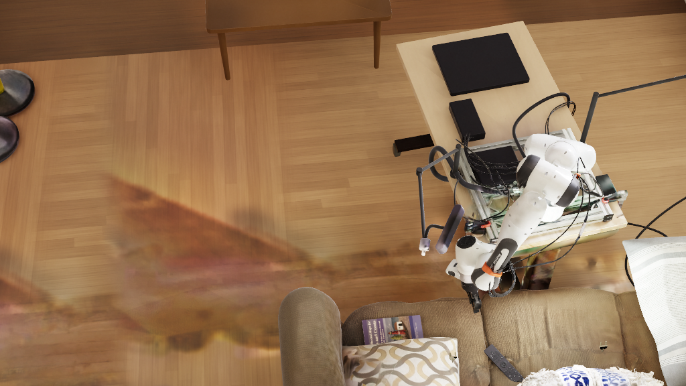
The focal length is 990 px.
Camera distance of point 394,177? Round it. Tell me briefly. 5.0 meters or so.
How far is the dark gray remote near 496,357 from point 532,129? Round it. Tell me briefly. About 1.0 meters, straight-line.
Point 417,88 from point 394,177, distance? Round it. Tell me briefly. Roughly 0.7 meters.
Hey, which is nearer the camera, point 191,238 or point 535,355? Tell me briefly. Point 535,355, it seems.
